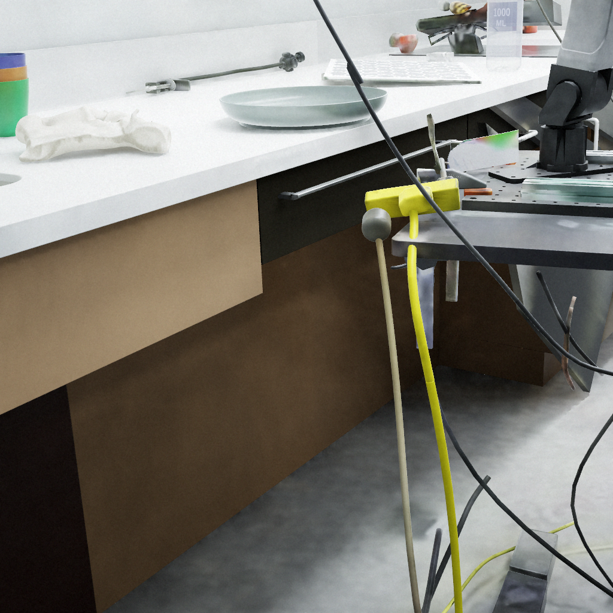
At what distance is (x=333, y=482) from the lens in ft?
6.940

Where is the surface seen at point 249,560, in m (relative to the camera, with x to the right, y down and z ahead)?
(-0.111, 0.493, 1.845)

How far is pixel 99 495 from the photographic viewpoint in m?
1.653

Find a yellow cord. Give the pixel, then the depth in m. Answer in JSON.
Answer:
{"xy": [426, 362], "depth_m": 1.030}

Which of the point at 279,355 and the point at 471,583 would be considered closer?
the point at 471,583

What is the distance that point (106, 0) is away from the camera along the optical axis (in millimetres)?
1743

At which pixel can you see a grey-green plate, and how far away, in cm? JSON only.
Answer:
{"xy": [343, 105], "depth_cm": 129.9}

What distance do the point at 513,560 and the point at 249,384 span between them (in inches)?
24.73

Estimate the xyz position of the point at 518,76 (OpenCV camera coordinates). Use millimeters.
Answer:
(420, -455, 1876)

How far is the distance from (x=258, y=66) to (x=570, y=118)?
95.1 cm

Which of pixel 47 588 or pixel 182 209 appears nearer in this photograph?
pixel 182 209

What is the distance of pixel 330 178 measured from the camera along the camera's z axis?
4.387ft

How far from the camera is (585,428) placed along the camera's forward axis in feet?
7.582

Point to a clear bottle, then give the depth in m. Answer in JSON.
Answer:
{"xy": [503, 55], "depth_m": 1.935}

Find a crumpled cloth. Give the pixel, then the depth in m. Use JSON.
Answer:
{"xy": [46, 136], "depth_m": 1.161}

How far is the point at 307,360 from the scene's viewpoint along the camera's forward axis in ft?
7.026

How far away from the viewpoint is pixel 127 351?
1.054m

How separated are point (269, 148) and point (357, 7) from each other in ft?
4.493

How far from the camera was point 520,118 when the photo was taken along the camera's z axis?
181.6 centimetres

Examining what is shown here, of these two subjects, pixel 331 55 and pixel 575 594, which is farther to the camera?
pixel 331 55

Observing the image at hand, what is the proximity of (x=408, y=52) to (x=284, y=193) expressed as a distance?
1.372 m
